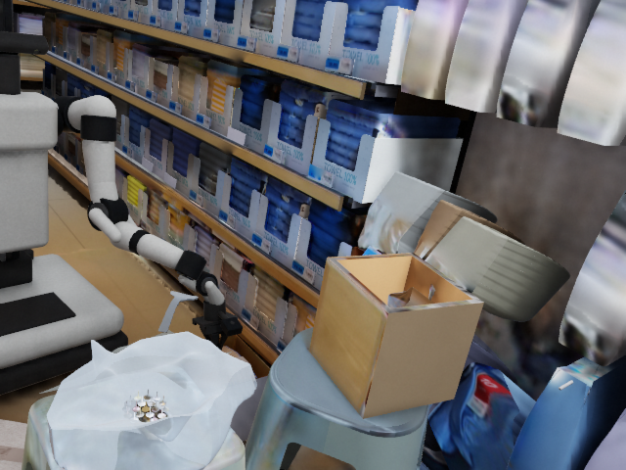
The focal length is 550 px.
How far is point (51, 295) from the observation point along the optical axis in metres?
1.576

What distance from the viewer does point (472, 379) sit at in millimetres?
1180

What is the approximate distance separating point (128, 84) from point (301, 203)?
3.847ft

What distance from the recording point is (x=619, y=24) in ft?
2.819

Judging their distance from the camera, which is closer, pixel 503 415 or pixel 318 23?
pixel 503 415

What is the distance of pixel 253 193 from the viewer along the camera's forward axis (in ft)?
5.436

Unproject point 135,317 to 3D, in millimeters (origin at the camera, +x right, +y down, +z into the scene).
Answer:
(-625, 291, 1922)

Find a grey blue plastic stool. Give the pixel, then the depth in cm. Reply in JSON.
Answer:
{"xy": [380, 444], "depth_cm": 88.1}

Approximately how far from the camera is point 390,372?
885mm

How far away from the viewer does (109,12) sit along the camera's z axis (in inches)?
91.25

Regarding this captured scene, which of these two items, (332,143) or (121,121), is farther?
(121,121)

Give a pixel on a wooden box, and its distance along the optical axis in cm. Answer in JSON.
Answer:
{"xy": [394, 352], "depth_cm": 87.1}

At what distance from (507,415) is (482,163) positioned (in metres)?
0.665

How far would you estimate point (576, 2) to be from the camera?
0.917 metres

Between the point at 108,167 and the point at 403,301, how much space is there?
879 mm

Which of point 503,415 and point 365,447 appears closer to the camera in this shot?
point 365,447

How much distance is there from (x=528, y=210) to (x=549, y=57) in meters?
0.515

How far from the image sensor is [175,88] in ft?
6.425

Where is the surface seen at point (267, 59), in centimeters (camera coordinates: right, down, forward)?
(-12.3, -47.3, 147.2)
